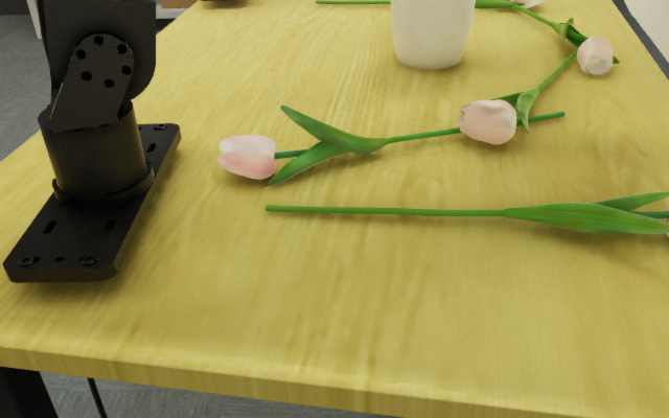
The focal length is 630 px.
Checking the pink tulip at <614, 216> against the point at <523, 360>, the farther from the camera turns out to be the pink tulip at <614, 216>.
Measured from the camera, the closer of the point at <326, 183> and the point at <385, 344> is the point at <385, 344>.
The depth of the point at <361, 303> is thirty-eight centimetres.
